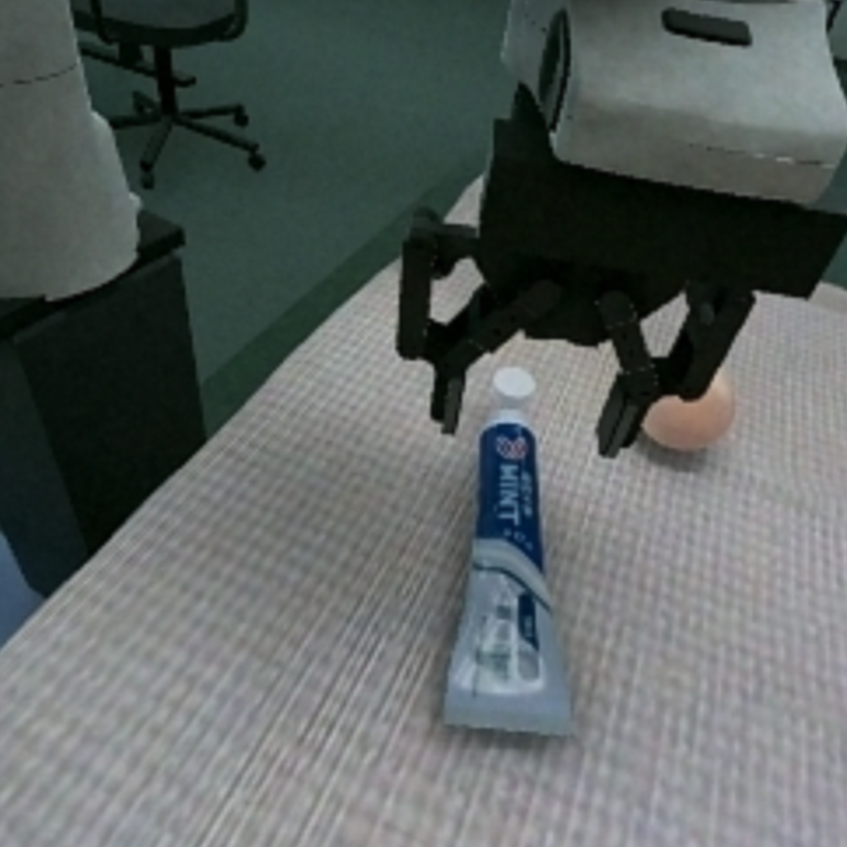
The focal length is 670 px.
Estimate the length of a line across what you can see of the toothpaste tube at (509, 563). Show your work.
Actual size ≈ 19.7 cm
Opposite edges: (509, 367), (509, 730)
Size in pixels = 730 - 367 = 363 px
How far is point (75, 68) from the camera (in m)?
0.423
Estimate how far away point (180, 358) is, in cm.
58.7
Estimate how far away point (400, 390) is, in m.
0.455
